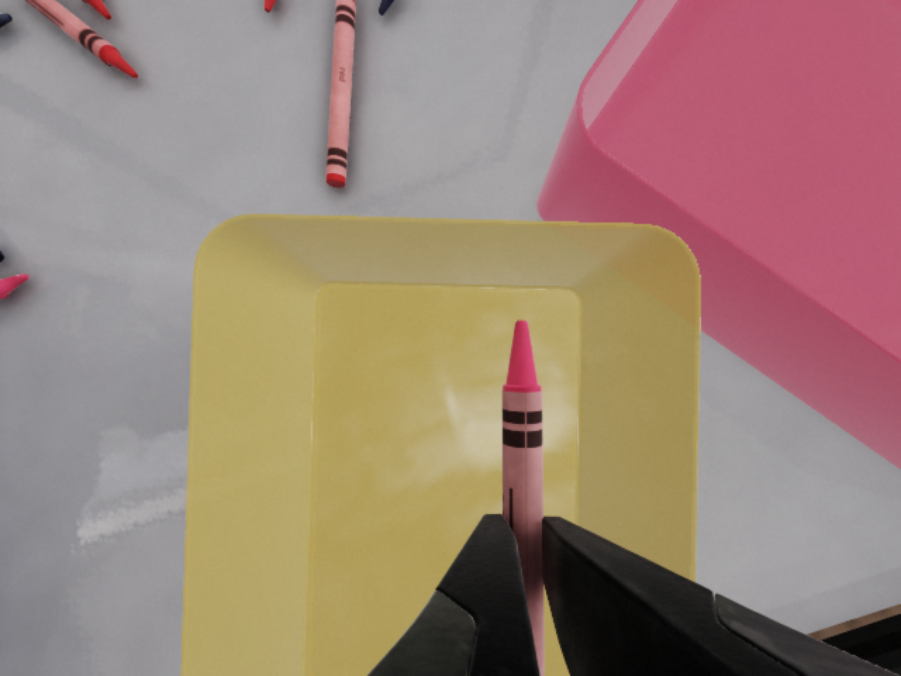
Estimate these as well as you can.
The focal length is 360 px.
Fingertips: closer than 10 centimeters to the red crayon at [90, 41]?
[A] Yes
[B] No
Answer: [B]
